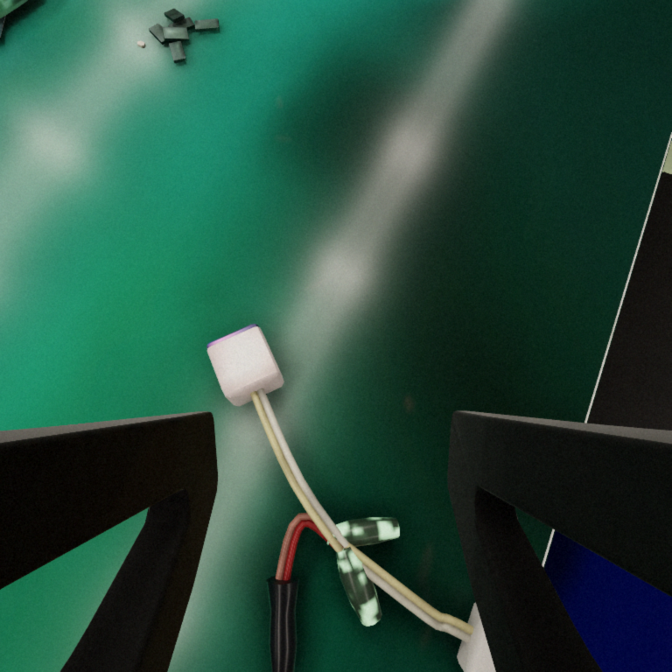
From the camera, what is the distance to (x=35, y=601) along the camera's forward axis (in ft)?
0.448

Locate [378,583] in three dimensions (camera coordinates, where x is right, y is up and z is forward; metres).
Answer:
(0.012, -0.071, 0.130)

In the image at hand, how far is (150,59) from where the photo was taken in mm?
203

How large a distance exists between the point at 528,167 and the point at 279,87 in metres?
0.113

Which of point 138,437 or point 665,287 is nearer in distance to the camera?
point 138,437

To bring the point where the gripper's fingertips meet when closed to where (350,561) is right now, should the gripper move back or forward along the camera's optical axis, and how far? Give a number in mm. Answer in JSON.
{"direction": "forward", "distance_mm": 52}

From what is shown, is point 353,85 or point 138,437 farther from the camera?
point 353,85

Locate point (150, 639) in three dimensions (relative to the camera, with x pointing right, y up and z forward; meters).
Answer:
(-0.021, -0.035, 0.052)

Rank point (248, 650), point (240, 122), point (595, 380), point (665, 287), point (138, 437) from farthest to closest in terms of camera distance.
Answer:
point (665, 287)
point (240, 122)
point (595, 380)
point (248, 650)
point (138, 437)

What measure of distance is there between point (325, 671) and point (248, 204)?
0.162 metres

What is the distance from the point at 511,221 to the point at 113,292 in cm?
15.7

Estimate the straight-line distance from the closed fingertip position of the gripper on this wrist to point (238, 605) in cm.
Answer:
9.1

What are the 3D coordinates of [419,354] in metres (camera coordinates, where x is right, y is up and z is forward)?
(0.030, -0.007, 0.163)

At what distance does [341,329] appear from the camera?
165 mm

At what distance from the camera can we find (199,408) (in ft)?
0.510

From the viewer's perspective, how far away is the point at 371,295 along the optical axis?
170mm

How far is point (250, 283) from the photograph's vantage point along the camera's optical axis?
170 millimetres

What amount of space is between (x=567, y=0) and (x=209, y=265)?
21.6 cm

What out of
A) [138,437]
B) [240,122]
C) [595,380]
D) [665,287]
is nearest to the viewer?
[138,437]

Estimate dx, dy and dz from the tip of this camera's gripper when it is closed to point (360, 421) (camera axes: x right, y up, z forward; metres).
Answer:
(0.009, -0.010, 0.077)

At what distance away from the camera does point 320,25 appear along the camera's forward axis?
211 millimetres

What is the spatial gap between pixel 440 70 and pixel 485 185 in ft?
0.207

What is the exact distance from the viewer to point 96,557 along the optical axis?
141 mm

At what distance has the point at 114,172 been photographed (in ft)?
0.604

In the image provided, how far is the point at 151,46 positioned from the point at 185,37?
0.016 m

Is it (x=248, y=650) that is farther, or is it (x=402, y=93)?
(x=402, y=93)

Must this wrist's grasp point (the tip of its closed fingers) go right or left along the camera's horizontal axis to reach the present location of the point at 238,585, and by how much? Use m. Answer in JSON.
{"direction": "left", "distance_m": 0.029}
